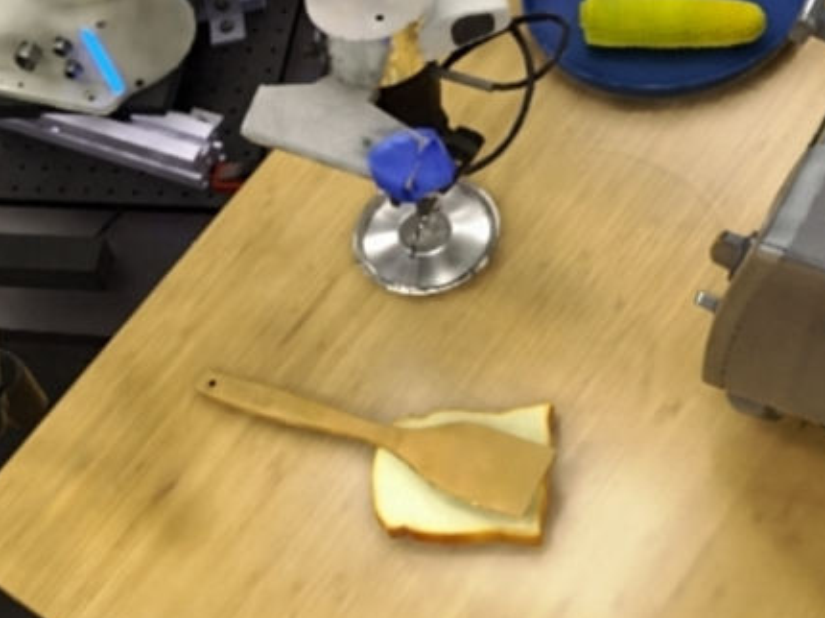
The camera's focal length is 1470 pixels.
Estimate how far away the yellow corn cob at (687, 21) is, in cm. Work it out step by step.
Real size ≈ 15.1 cm
Edges: (579, 17), (765, 25)
Apparent size = √((765 - 579)² + (25 - 17)²) = 186 px
Depth = focal length · real size / apparent size = 1470 · 15.1 / 186 = 119.3 cm
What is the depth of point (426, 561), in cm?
108.5
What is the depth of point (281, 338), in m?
1.201
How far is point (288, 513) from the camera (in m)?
1.127
